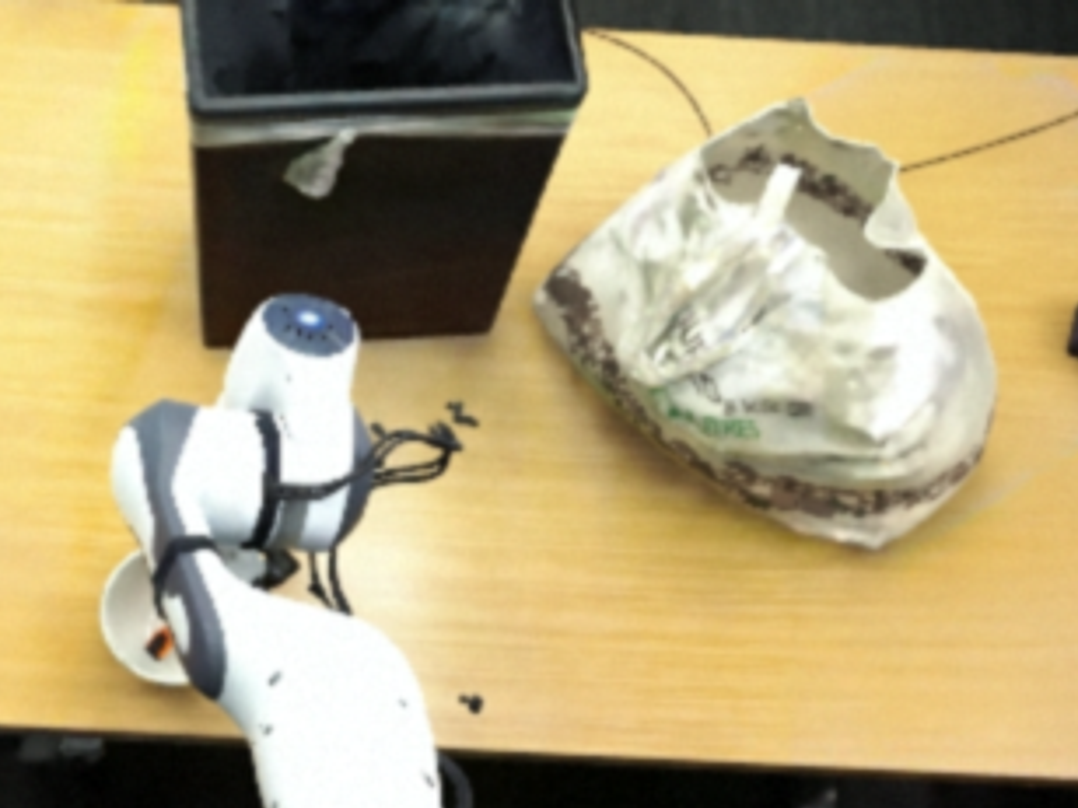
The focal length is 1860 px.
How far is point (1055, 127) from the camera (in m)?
1.878
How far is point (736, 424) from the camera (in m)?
1.580
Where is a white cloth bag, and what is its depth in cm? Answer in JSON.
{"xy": [806, 417], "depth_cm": 155.9}
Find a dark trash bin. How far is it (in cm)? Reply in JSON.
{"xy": [428, 271], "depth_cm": 164.5}
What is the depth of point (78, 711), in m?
1.641
